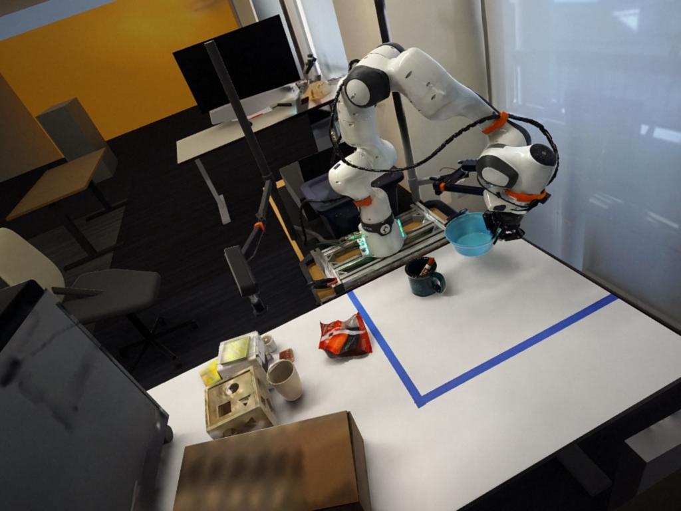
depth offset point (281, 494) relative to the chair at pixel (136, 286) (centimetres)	-151.5
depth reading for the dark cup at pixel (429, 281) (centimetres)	126.6
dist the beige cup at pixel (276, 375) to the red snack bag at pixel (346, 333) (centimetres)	23.3
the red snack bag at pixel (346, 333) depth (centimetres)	118.1
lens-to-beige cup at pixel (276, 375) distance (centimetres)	113.6
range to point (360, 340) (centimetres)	118.8
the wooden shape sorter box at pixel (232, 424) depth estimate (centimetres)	97.5
